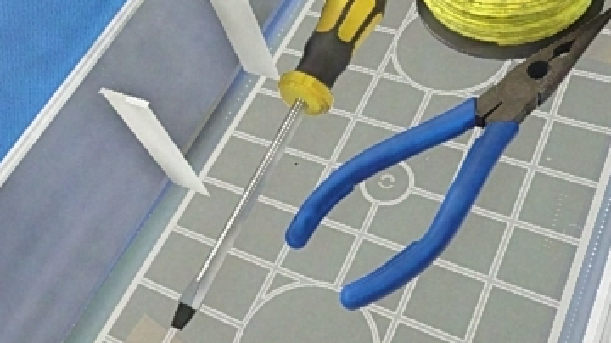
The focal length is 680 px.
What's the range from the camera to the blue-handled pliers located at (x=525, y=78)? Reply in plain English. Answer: The distance between the lens and the blue-handled pliers located at (x=525, y=78) is 25.6 centimeters.
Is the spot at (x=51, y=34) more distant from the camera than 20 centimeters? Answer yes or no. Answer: Yes.
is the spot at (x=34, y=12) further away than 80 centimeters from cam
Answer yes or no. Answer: No.
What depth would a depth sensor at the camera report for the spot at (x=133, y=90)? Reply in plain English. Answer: The spot at (x=133, y=90) lies at roughly 24.3 centimeters from the camera.
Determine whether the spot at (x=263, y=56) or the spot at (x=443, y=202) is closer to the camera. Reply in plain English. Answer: Checking the spot at (x=263, y=56) against the spot at (x=443, y=202), the one with less depth is the spot at (x=443, y=202).
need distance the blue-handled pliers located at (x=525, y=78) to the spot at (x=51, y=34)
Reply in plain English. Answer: The distance separating the blue-handled pliers located at (x=525, y=78) and the spot at (x=51, y=34) is roughly 23.9 centimeters.
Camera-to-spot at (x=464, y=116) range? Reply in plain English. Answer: From the look of it, the spot at (x=464, y=116) is 25.3 centimeters from the camera.
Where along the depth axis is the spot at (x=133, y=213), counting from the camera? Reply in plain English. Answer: The distance between the lens and the spot at (x=133, y=213) is 26.2 centimeters.
